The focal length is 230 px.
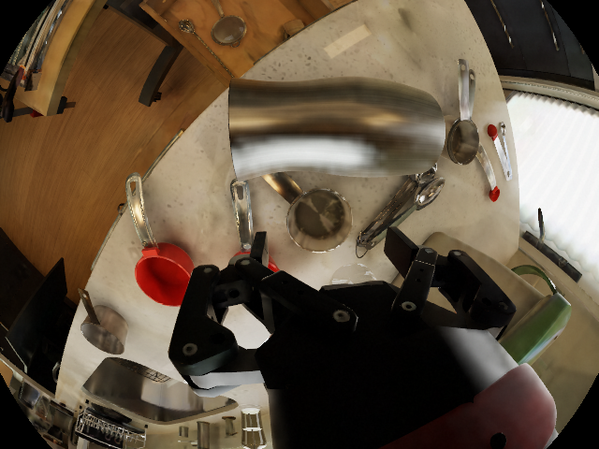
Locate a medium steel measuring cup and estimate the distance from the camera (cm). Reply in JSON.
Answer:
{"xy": [326, 220], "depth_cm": 24.3}

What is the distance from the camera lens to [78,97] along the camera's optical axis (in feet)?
2.261

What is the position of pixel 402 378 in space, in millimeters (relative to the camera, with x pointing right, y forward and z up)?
(19, 32, -28)

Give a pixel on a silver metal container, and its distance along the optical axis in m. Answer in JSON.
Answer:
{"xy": [385, 128], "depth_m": 0.134}

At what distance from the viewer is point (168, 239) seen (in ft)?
0.762

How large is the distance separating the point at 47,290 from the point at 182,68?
145.9 cm

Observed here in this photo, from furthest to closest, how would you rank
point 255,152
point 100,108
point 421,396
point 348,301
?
point 100,108, point 255,152, point 348,301, point 421,396

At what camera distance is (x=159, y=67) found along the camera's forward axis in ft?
2.142

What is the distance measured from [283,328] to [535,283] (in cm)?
64.5

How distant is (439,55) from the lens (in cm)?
18.1

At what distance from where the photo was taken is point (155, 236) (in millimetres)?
227

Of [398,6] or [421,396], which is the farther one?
[398,6]

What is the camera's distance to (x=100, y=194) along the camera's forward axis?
3.205ft

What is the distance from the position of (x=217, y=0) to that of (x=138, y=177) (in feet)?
1.489

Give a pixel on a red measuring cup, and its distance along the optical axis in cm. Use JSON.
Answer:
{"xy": [168, 281], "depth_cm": 25.3}

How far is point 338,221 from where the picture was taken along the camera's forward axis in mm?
243

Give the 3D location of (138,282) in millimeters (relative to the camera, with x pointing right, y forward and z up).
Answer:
(-182, 211, -65)

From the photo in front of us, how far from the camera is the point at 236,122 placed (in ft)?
0.399

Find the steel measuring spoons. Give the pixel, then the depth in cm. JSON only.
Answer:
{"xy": [374, 231], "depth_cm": 26.6}

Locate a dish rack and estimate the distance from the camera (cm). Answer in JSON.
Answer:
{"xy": [125, 418], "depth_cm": 55.5}

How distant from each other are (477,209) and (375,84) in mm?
303

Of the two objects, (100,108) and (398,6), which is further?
(100,108)
